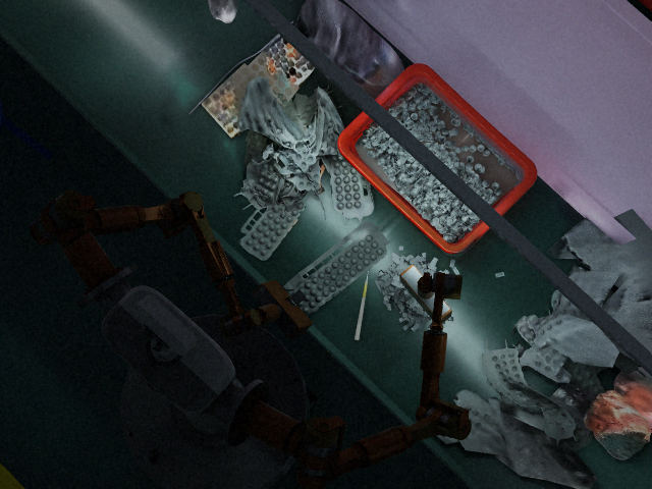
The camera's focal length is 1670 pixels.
**Roughly how far is the dark gray sheet at pixel (573, 394) from the gray molded sheet at pixel (356, 258) in the actual scene? In m, please.**
0.68 m

**I'm checking: the spot at (347, 140) further than 1.9 m from the camera?**
Yes

**Is the separation between the spot at (119, 289) and the camera under 2 m?**
No

**Let me know the depth of the red plastic basket at pixel (420, 75). In m, please.**
4.48 m

**What's the spatial distance between the red plastic basket at pixel (420, 75) and the patterned sheet at pixel (230, 90)? In m, please.**
0.53 m

